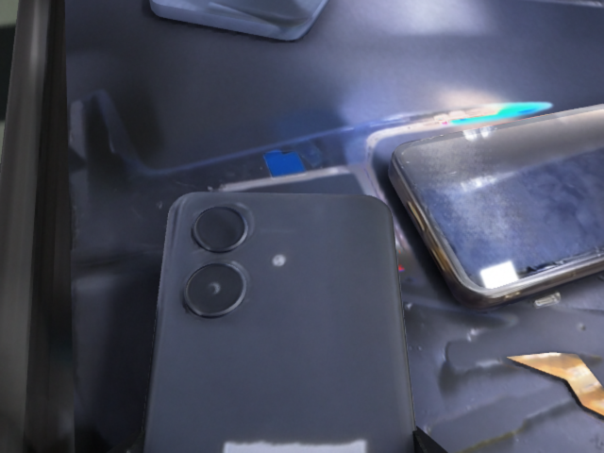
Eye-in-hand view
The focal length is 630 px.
Checking the point at [125, 188] against the orange flex cable at [588, 393], the farther from the camera turns out to be the point at [125, 188].
The distance from the camera to the dark phone at [506, 250] is 0.239 metres.
From the viewpoint of this photo, the point at [206, 75] is 0.310 metres away.
The actual distance between the dark phone at [506, 250] and the point at [359, 314] is close to 0.074 metres.
Along the camera's viewing axis, the point at [58, 44] is 0.398 metres out.
Along the camera's viewing axis, the point at [511, 178] is 0.259 metres out.
The depth at the point at [359, 314] is 0.199 metres.
Measured in 3D, the distance from the orange flex cable at [588, 393] to the point at [239, 128] is 0.179 metres.
